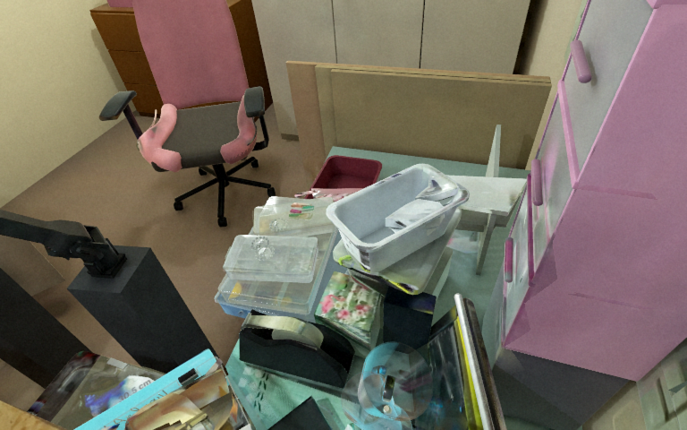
* **depth of the small clear box at (289, 253):** 72.7cm
* **depth at the floral box at (349, 311):** 66.8cm
* **depth to the pink swivel chair at (205, 31):** 197.1cm
* **the clear compartment case at (299, 296) ↔ the spot at pixel (394, 125) distance:** 64.7cm
* **measured depth of the spot at pixel (160, 370):** 117.7cm
* **the clear compartment case at (299, 296) depth from viewpoint:** 69.1cm
